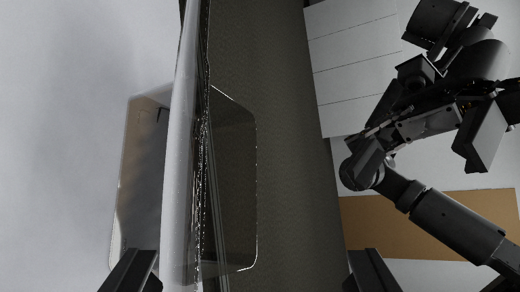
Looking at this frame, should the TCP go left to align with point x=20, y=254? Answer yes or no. yes
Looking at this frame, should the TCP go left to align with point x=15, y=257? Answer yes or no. yes
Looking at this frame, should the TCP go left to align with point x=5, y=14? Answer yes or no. yes
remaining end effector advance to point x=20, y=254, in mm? 84 mm
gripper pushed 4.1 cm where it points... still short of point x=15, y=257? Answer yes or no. yes
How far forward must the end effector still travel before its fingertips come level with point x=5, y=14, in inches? 7.0 in
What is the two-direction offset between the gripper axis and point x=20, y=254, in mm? 203 mm left; 85 mm down
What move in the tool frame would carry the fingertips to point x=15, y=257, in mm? 204 mm left; 85 mm down; 81 mm forward
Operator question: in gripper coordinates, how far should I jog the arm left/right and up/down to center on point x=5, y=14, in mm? 227 mm left; 106 mm up
